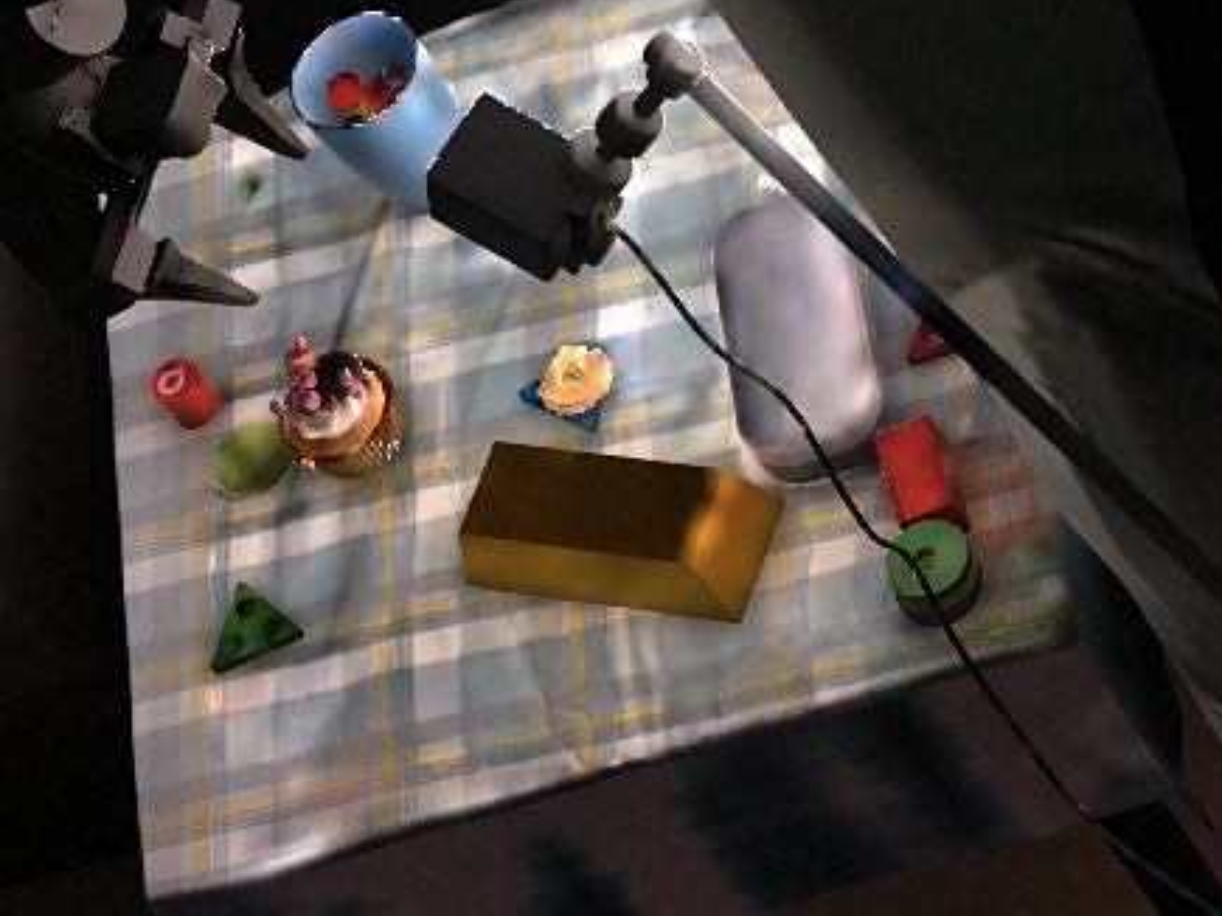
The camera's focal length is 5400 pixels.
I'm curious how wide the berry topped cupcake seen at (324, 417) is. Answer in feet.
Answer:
0.2
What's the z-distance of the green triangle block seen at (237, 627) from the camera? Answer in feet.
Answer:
9.4
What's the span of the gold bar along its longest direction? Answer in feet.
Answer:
0.5
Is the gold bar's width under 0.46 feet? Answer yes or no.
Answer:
yes
